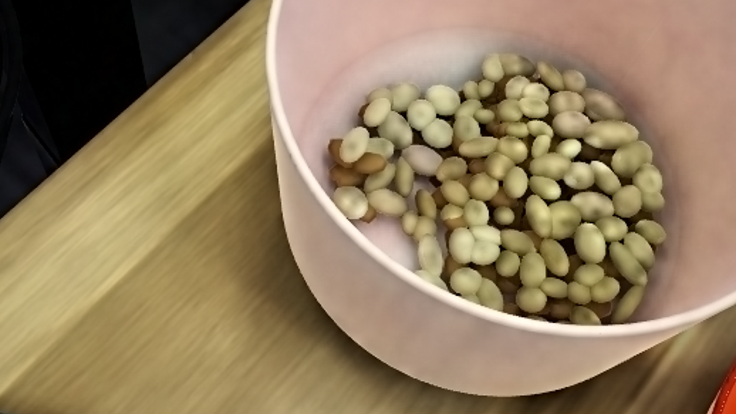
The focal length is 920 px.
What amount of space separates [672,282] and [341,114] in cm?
10.7

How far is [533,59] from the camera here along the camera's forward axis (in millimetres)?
294

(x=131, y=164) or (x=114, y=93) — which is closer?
(x=131, y=164)

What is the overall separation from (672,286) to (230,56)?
0.153 m

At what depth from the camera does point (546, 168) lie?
0.882 feet

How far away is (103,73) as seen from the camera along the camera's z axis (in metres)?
0.557

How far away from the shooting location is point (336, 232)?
186 mm

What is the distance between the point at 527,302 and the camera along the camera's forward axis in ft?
0.853

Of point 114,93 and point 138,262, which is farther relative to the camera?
point 114,93

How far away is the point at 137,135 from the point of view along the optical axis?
28.5 centimetres

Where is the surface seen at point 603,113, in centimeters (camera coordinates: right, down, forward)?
(7.0, -2.8, 27.9)

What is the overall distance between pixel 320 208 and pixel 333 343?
8.8cm

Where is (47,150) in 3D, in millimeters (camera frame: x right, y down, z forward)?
(-225, -40, 629)

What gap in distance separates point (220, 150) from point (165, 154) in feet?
0.057

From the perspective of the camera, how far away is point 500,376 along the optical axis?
8.53 inches

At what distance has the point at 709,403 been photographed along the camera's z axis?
0.269 meters

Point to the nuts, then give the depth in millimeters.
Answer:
[503, 188], 273 millimeters
